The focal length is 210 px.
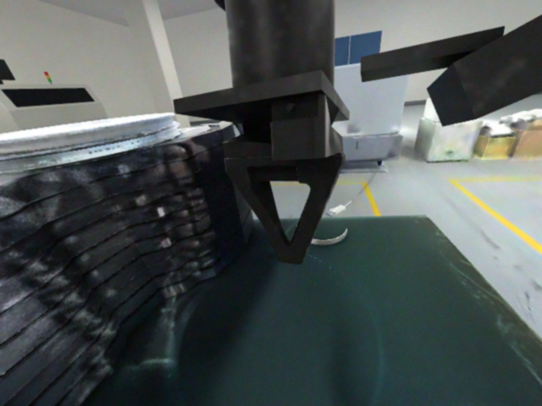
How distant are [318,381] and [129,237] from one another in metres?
0.215

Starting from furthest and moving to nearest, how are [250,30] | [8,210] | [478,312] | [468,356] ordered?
[478,312]
[468,356]
[8,210]
[250,30]

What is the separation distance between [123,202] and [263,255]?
0.612 ft

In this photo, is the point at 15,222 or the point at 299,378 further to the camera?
the point at 299,378

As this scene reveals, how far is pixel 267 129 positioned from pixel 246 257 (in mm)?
210

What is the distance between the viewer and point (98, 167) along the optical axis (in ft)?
0.586

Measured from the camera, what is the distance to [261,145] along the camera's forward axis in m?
0.114

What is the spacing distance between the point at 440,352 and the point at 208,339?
20.9cm

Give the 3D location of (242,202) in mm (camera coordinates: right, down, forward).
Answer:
(-43, -1, 327)

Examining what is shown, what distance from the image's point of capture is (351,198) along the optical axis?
191.8 cm

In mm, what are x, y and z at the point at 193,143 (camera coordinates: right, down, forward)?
(-80, -62, 222)

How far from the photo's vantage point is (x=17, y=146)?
141mm

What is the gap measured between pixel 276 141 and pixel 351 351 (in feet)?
0.663

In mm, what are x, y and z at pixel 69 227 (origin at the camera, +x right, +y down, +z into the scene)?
(-164, 20, 175)

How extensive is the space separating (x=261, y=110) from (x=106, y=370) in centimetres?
25.9

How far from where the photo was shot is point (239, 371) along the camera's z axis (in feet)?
0.609

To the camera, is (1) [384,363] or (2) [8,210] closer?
(2) [8,210]

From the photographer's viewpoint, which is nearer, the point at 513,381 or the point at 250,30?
the point at 250,30

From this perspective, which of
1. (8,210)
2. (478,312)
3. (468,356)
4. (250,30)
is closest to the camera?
(250,30)

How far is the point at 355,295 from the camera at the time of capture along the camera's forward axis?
0.239m

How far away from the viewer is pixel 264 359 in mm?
192

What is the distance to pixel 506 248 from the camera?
121.2cm

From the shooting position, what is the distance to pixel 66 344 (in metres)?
0.163
